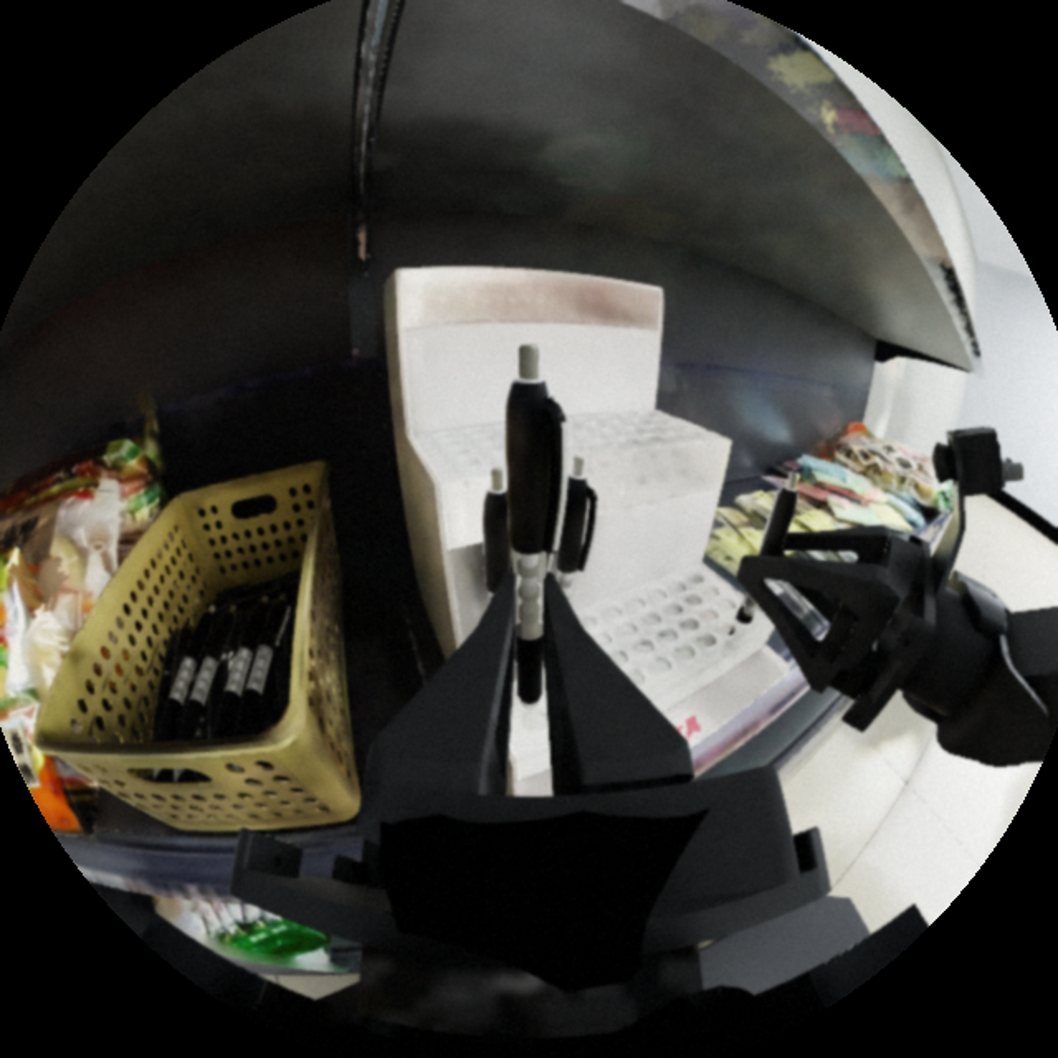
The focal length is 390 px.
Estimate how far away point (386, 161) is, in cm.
15.3
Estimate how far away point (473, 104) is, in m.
0.102
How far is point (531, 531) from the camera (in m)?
0.105
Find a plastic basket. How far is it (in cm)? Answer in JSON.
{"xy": [303, 764], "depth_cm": 11.7}
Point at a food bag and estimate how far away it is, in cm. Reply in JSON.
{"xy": [147, 491], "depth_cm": 23.2}
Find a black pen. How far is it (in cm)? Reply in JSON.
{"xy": [526, 471], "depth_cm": 9.6}
